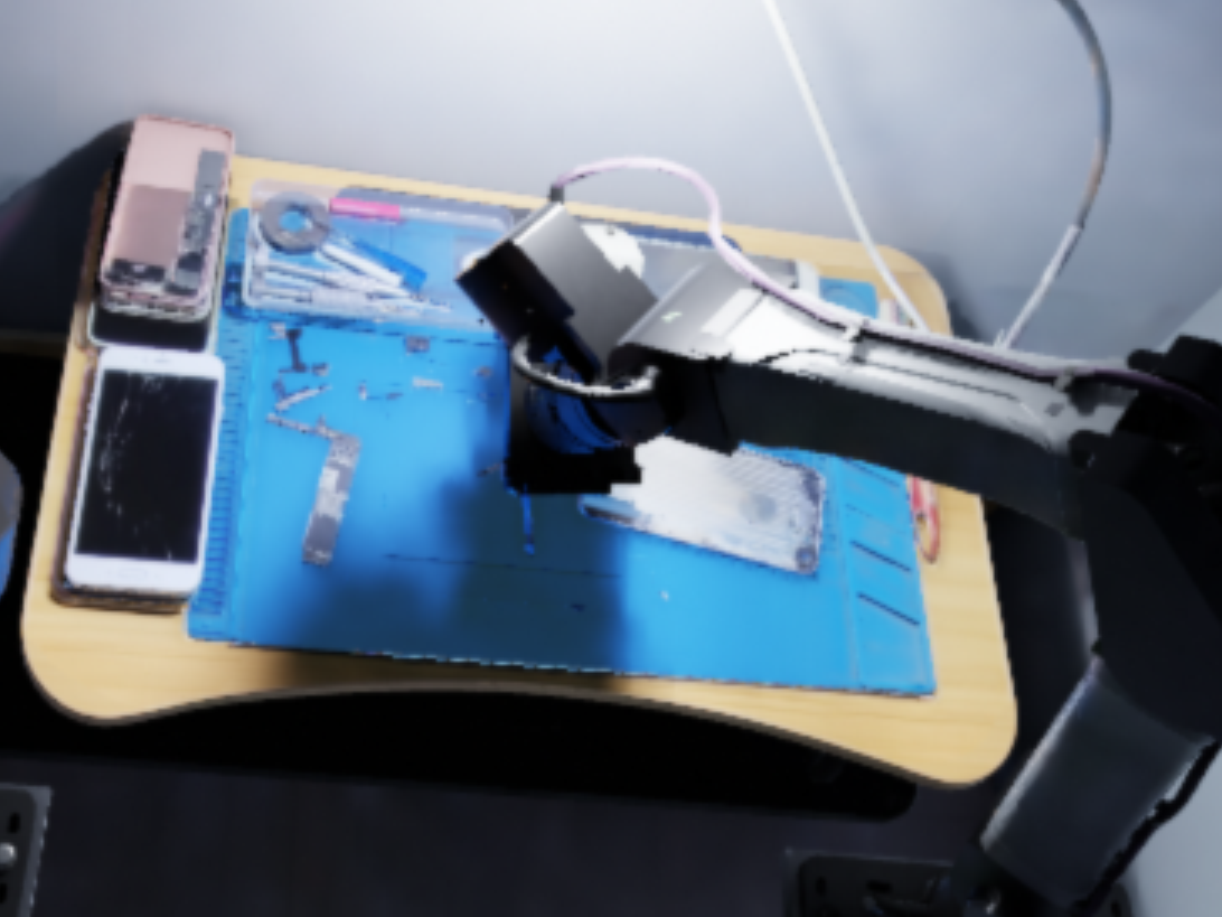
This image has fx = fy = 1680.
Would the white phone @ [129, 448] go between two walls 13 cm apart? Yes.
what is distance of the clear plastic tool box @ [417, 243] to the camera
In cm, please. About 111.8 cm.
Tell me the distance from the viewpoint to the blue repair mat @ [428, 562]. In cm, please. About 100.7 cm.
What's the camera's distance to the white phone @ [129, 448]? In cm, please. About 99.0 cm.
